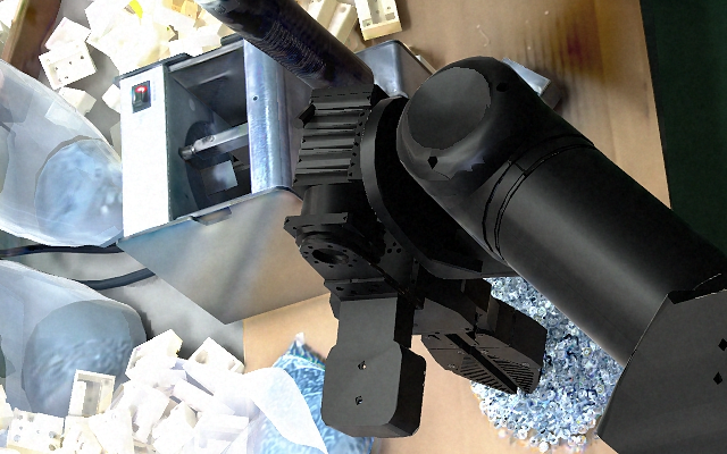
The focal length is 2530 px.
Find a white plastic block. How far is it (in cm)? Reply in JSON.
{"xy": [387, 10], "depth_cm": 176.5}
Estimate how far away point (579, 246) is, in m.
1.235
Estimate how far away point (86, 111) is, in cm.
187.6
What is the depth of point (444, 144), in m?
1.280
